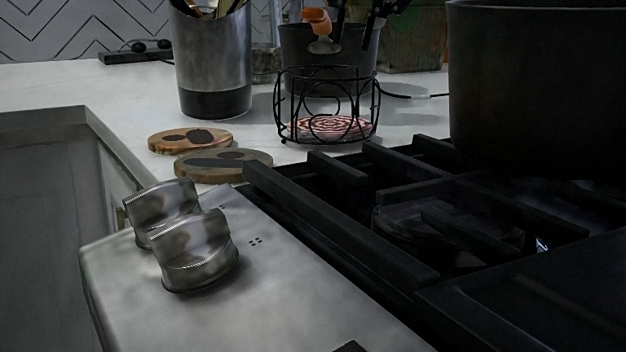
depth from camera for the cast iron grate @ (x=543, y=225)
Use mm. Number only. 388
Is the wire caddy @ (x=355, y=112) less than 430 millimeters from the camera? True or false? false
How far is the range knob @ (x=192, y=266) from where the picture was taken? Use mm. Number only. 370
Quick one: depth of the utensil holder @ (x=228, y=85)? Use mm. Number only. 797
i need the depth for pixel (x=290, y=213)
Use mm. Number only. 465
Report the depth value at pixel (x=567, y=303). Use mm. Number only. 298
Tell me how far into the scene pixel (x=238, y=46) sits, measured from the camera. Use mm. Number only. 793
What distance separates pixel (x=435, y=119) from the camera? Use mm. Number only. 812
